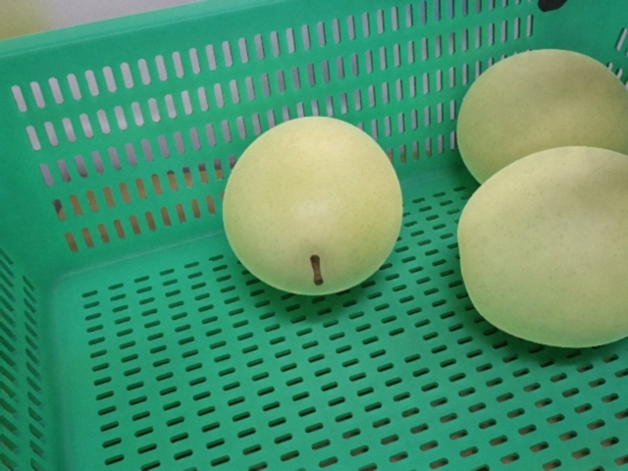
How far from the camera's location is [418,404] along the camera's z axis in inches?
9.75

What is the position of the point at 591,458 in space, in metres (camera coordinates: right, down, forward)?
(0.095, 0.077, 0.228)

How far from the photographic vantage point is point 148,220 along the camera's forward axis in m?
0.348

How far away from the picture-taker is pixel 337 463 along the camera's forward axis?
0.231 m

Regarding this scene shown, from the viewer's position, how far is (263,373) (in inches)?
10.34

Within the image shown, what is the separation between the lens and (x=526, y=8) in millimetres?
327

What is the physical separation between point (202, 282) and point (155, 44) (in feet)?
0.346

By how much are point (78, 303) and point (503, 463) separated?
0.624 ft

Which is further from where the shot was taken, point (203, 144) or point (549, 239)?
point (203, 144)

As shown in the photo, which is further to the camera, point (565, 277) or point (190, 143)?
point (190, 143)

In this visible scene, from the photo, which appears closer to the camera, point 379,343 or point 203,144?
point 379,343

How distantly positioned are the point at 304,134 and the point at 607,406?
151mm

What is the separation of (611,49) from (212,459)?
0.263 m

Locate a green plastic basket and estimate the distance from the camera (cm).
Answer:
[74,434], 24.6 cm

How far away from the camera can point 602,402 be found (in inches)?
9.61

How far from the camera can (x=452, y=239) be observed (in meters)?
0.314

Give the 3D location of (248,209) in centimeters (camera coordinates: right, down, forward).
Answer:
(-2.4, -1.0, 24.6)

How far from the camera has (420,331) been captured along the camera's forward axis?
27.4cm
